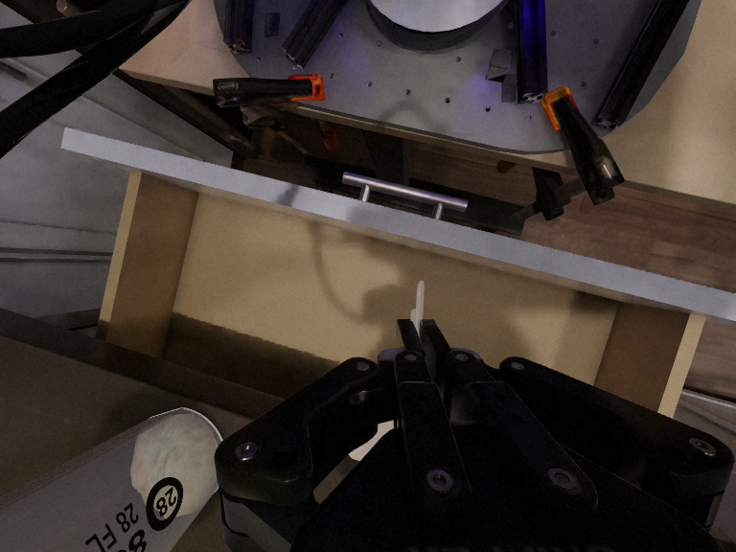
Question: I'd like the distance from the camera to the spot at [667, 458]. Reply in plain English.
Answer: The spot at [667, 458] sits about 7.8cm away.

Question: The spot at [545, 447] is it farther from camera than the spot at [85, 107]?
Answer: no

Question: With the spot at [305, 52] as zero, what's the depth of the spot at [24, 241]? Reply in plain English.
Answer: Roughly 21.5cm farther from the camera.

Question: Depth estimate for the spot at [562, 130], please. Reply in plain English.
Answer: Close to 30.6cm.

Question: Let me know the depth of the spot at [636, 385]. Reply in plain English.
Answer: Somewhere near 30.3cm.

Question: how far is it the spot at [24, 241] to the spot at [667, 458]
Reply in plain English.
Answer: That's roughly 78.9cm.

